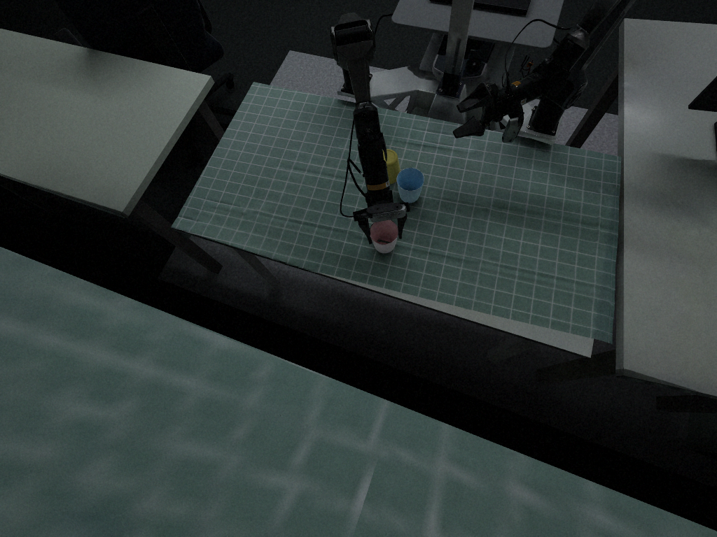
1. Check if the surface at column 551, row 449 is closer to camera than the blue cup @ column 407, row 177. Yes or no?
No
2. What's the extra depth of the surface at column 165, row 10 beyond the pink cup @ column 386, row 228, in metres?
Approx. 0.452 metres
3. depth from camera for the surface at column 521, row 115
(in metres)
Approx. 0.812 metres
4. How much larger is the depth of the surface at column 221, row 303 than that of the surface at column 547, row 437, in metres?
Approx. 0.334 metres
5. Say the depth of the surface at column 283, row 190. (in metres)
Approx. 1.120 metres
6. What depth does the camera see the surface at column 350, row 129 at, in metres?
Approx. 1.179 metres
7. How far would I have to move to get from the pink cup @ column 386, row 228 to the blue cup @ column 407, row 177 in a straight line, in metres?
Approx. 0.169 metres
